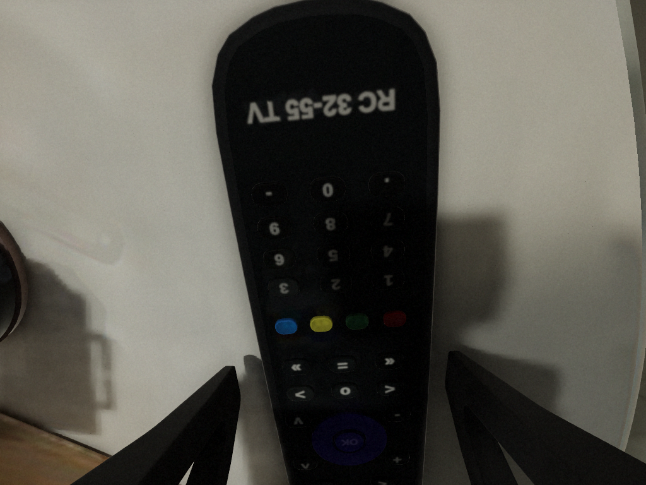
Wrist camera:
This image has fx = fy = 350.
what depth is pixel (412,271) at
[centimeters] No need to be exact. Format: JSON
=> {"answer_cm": 9}
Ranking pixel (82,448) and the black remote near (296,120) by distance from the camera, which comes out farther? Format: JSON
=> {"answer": "pixel (82,448)"}
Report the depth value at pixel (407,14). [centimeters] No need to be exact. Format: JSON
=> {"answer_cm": 7}
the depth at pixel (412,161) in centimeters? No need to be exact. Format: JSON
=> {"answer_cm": 7}
